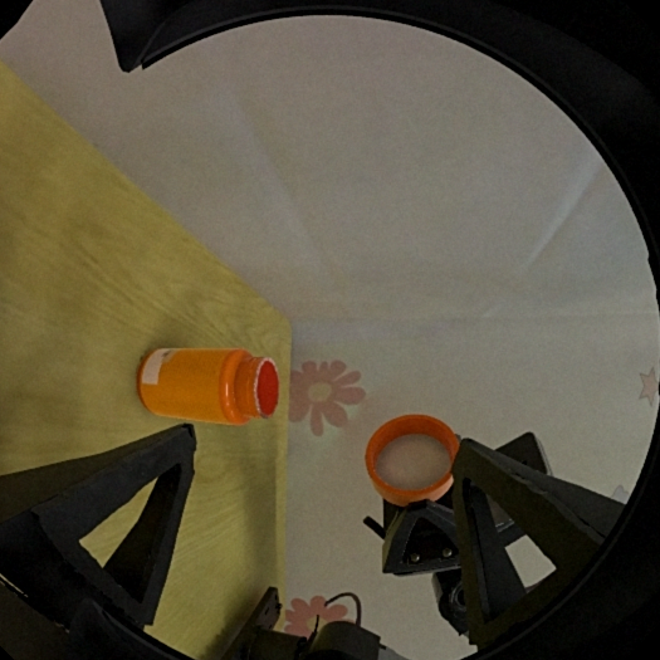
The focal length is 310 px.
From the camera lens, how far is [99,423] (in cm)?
15.3

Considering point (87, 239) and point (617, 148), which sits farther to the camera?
point (87, 239)

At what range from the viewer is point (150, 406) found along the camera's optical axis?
19.0 centimetres

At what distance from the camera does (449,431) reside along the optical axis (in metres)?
0.15

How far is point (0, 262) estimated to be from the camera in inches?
3.44

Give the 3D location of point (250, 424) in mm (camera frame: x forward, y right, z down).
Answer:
(372, -100, 120)

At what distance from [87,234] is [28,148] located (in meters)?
0.07

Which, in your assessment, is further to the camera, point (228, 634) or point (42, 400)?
point (228, 634)

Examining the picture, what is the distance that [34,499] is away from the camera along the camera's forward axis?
3.0 centimetres

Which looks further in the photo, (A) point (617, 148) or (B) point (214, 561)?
(B) point (214, 561)

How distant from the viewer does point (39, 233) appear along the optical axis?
0.362ft

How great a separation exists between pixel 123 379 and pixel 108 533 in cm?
11.2

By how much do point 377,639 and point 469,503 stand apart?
0.34 meters

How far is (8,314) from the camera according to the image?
94 mm

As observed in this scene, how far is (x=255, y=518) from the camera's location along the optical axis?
357 millimetres

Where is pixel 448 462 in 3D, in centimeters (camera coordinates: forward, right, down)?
(15.2, 6.6, 7.3)

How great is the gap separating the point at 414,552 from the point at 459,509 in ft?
0.38
